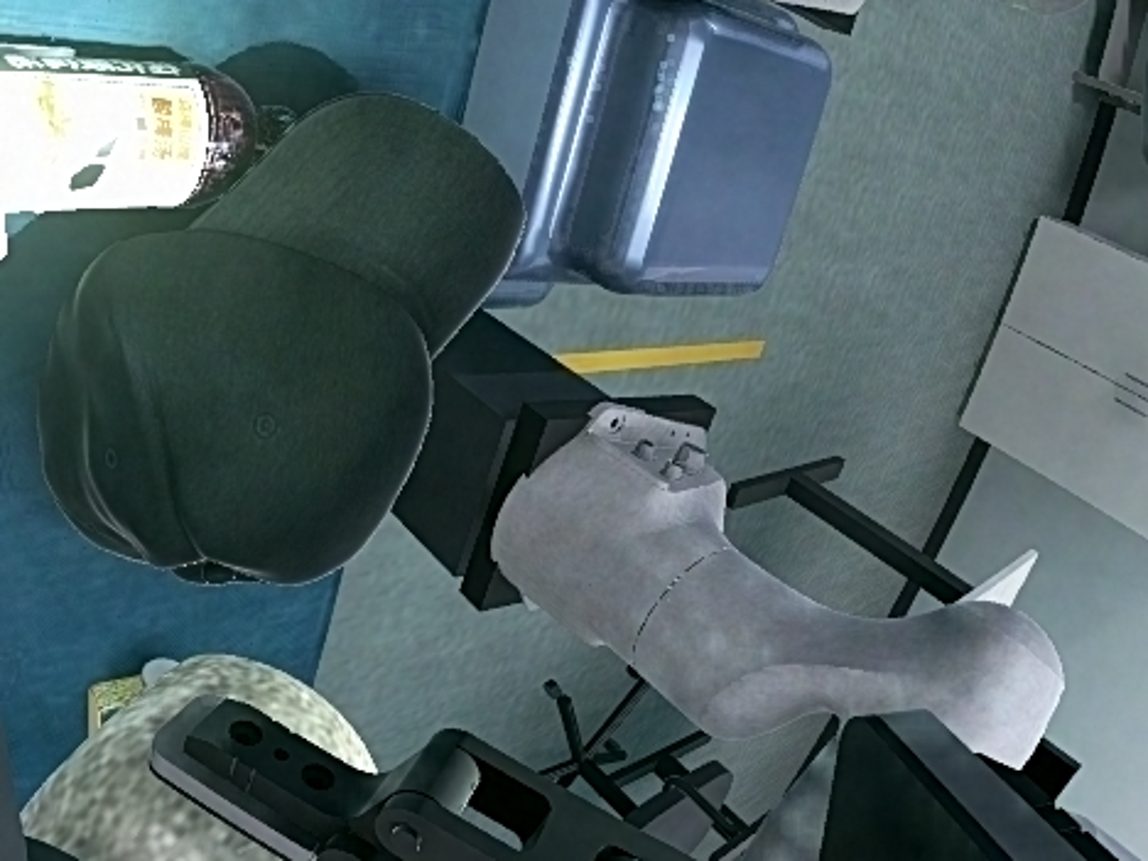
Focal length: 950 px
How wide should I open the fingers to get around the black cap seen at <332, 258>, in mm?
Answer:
approx. 163 millimeters
